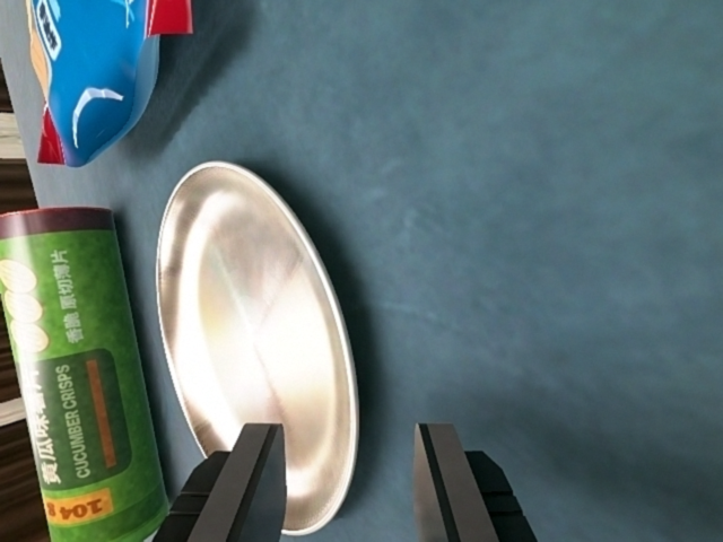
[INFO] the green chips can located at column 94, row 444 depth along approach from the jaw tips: 151 millimetres.
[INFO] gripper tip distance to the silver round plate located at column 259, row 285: 98 millimetres.
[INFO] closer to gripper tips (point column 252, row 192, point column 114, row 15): Point column 252, row 192.
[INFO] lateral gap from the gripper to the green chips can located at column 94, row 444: 152 millimetres to the left.
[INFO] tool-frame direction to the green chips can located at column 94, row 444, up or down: Down.
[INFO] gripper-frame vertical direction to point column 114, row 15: Up.
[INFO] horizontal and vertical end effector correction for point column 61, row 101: 125 millimetres to the left / 84 millimetres up.
